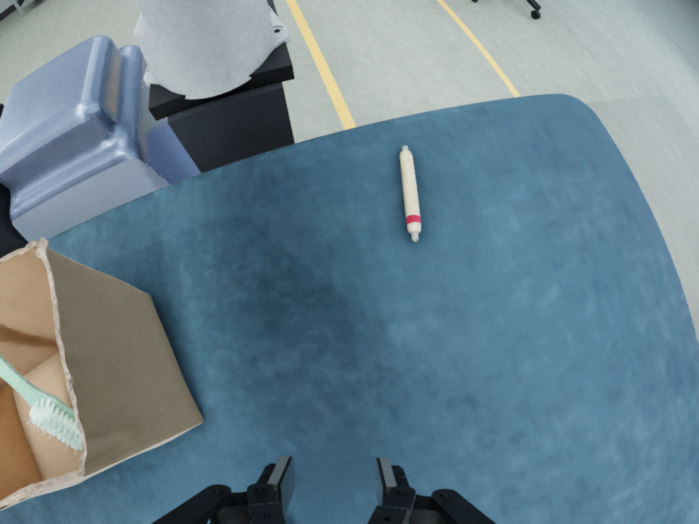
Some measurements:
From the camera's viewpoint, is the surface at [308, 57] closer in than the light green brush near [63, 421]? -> No
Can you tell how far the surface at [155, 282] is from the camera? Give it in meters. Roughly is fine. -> 0.30 m
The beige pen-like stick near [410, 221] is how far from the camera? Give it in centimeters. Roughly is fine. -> 30 cm
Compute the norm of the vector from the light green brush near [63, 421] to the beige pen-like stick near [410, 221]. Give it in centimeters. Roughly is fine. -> 35 cm
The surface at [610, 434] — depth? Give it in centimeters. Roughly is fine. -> 26 cm
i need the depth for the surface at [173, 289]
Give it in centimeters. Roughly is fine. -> 30 cm
